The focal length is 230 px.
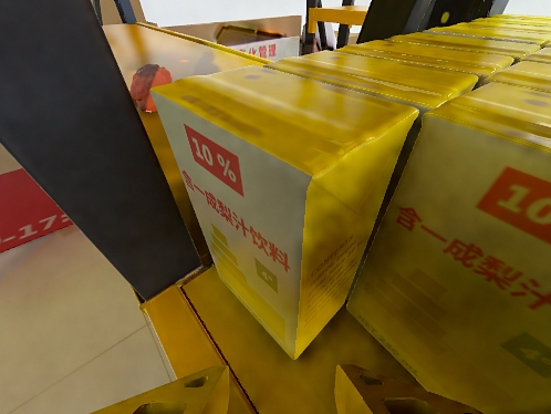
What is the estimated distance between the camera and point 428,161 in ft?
0.19

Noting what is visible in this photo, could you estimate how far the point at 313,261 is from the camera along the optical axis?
0.06 meters

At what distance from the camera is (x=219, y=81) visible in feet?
0.24

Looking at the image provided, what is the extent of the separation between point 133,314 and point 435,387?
1044 millimetres

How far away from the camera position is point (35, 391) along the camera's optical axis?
2.359 ft

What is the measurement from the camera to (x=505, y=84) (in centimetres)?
6.8

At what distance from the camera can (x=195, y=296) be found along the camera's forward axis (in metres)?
0.13

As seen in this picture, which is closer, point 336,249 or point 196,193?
point 336,249

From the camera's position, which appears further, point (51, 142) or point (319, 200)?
point (51, 142)

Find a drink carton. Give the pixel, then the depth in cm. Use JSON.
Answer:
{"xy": [298, 176], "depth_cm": 3.8}

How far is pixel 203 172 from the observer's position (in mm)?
70

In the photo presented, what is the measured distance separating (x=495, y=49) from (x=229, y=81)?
0.12 metres

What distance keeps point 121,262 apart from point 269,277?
8.0cm

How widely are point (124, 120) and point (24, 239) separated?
1594mm

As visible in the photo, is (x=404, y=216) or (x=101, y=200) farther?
(x=101, y=200)

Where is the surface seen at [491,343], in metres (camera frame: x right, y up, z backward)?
(0.061, -0.039, -0.062)

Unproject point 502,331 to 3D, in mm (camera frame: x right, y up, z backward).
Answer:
(61, -33, -58)

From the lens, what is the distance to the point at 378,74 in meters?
0.07
